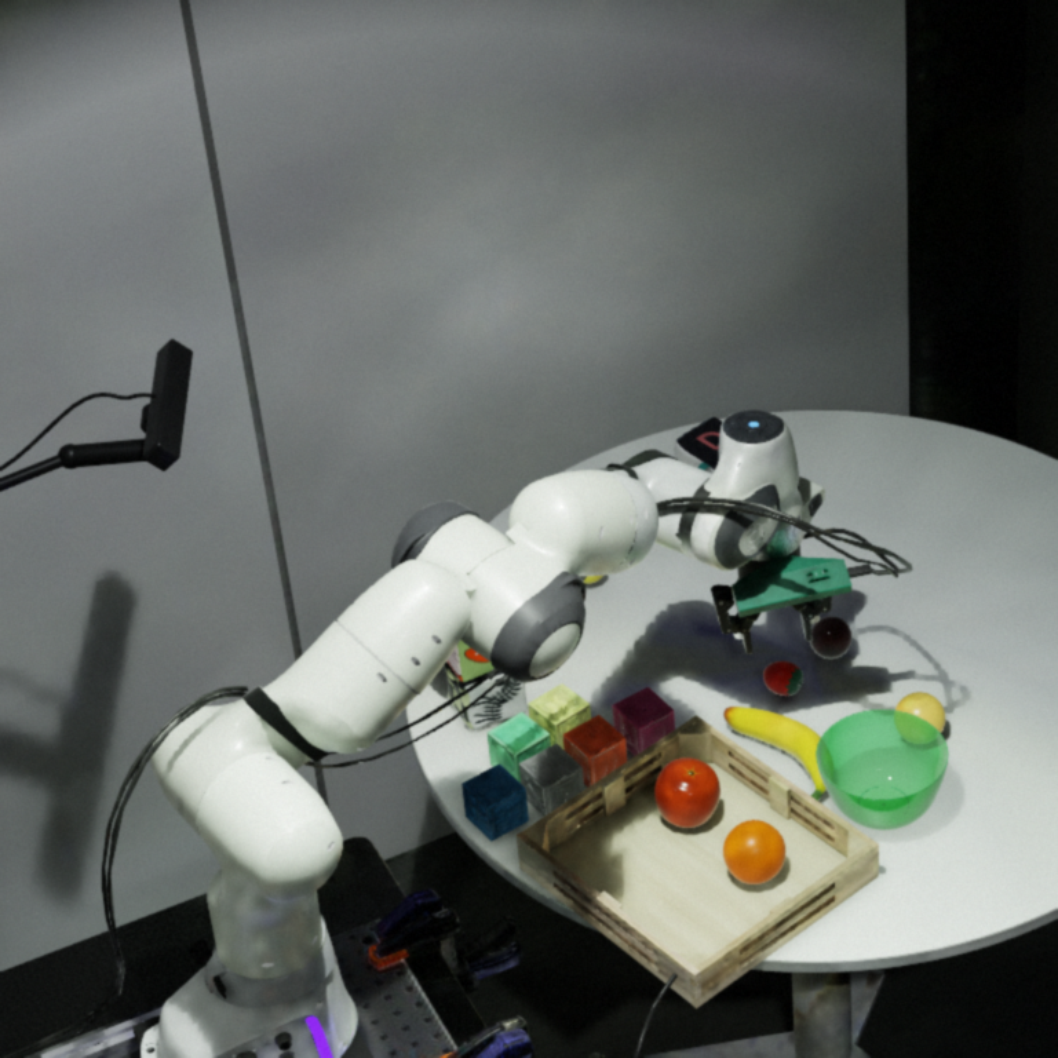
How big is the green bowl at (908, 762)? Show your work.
Real span: about 15.0 cm
Edges: (839, 720), (928, 809)
Span in the image = sqrt((928 - 839)^2 + (809 - 720)^2) = 126 px
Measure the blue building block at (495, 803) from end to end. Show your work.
Real span: about 7.4 cm
Edges: (480, 774), (510, 830)
Span in the image = sqrt((510 - 480)^2 + (830 - 774)^2) = 64 px
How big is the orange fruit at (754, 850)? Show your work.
Real span: about 7.1 cm
Edges: (731, 874), (776, 829)
Span in the image = sqrt((776 - 731)^2 + (874 - 829)^2) = 64 px
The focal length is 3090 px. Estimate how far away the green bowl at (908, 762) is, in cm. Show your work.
Distance = focal length * real span / span in the image = 3090 * 15.0 / 126 = 367.9 cm
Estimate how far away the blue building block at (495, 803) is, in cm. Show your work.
Distance = focal length * real span / span in the image = 3090 * 7.4 / 64 = 357.3 cm
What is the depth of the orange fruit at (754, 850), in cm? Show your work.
Distance = focal length * real span / span in the image = 3090 * 7.1 / 64 = 342.8 cm
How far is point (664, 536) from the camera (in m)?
3.42
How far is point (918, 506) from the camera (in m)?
3.97
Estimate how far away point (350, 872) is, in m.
3.50
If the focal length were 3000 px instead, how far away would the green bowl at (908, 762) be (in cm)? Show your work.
Distance = focal length * real span / span in the image = 3000 * 15.0 / 126 = 357.1 cm
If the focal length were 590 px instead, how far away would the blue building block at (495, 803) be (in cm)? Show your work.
Distance = focal length * real span / span in the image = 590 * 7.4 / 64 = 68.2 cm
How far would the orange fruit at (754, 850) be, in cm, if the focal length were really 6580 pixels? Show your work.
Distance = focal length * real span / span in the image = 6580 * 7.1 / 64 = 730.0 cm
